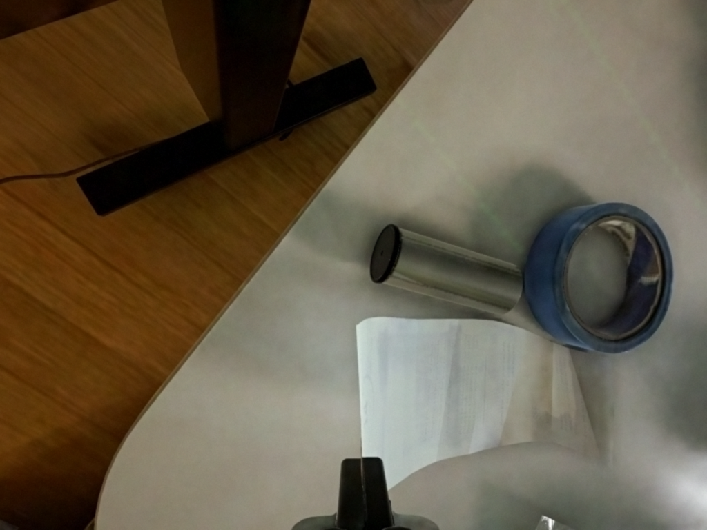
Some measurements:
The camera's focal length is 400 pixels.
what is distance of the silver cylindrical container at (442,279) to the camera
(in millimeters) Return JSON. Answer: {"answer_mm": 217}
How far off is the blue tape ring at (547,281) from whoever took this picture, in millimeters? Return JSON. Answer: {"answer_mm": 247}
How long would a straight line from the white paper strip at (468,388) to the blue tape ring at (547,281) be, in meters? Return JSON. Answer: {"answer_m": 0.081}
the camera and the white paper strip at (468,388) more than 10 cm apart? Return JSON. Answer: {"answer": true}
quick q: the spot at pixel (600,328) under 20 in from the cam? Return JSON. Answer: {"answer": true}
